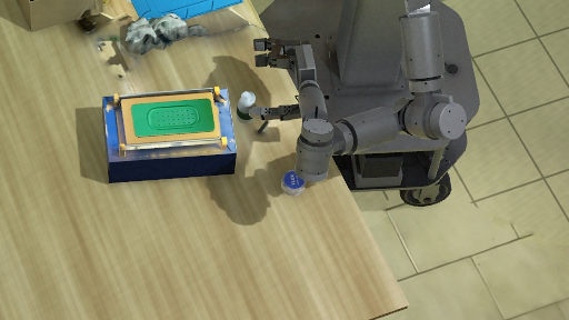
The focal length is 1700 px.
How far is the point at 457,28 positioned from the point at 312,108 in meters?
1.14

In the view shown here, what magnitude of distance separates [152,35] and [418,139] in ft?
2.59

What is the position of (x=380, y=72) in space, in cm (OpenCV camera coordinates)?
(23.6, -21.4, 416.9)

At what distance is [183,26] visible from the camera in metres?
3.74

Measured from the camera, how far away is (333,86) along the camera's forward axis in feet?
13.82

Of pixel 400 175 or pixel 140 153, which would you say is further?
pixel 400 175

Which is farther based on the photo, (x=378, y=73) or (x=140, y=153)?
(x=378, y=73)

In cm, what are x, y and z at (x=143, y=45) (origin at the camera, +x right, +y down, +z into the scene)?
(-30.7, -25.1, 371.6)

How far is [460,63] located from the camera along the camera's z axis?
4.28 meters

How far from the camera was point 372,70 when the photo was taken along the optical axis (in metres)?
4.16

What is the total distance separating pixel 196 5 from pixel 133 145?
484mm

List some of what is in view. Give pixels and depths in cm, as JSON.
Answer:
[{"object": "grey rag", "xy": [151, 32], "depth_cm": 370.1}, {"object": "blue machine", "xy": [171, 162], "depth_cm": 349.3}]

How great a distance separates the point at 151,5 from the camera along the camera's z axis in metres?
3.79

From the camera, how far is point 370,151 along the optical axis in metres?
4.12

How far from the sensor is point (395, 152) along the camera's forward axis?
13.751ft

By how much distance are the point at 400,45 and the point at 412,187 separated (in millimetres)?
402

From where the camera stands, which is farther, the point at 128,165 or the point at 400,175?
the point at 400,175

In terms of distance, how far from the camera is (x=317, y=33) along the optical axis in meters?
4.30
